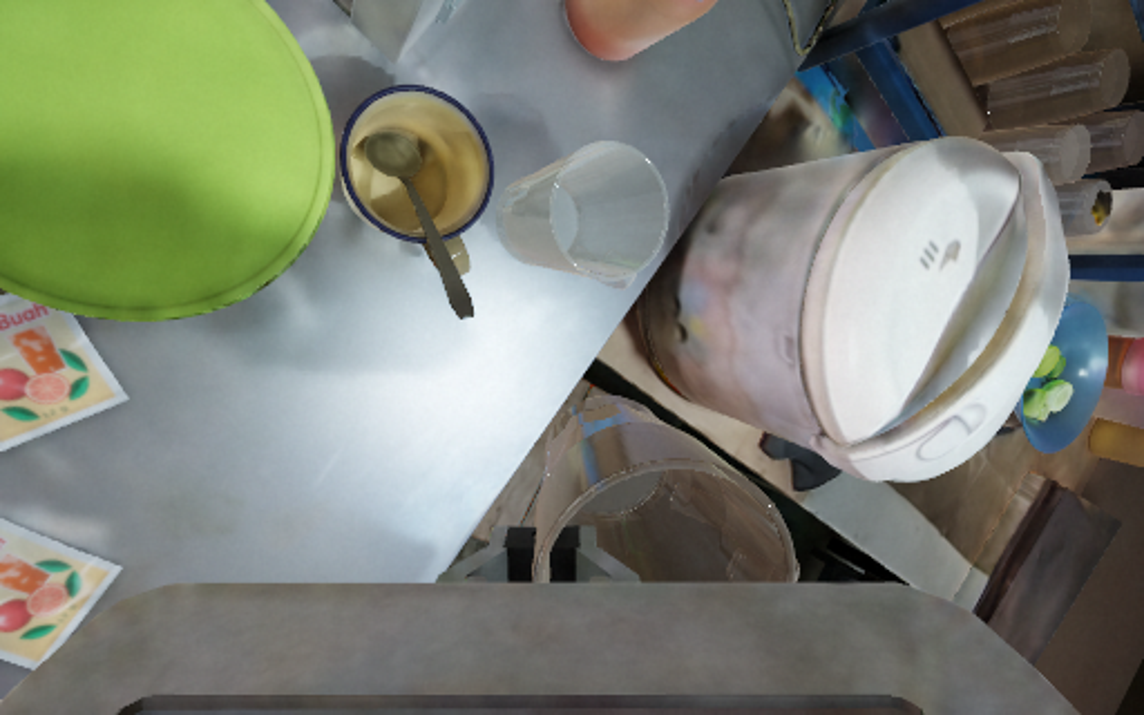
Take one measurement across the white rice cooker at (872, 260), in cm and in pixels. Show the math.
Real size ≈ 23.0 cm
Opposite edges: (790, 442), (927, 140)
Size in the image = √((927 - 790)² + (442 - 140)²) = 332 px
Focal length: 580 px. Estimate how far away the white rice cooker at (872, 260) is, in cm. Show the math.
Depth = focal length × real size / size in the image = 580 × 23.0 / 332 = 40.2 cm
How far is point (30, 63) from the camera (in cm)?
19.7
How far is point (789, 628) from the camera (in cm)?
12.4
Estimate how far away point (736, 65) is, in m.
0.486
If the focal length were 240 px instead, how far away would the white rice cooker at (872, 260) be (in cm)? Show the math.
Depth = focal length × real size / size in the image = 240 × 23.0 / 332 = 16.6 cm
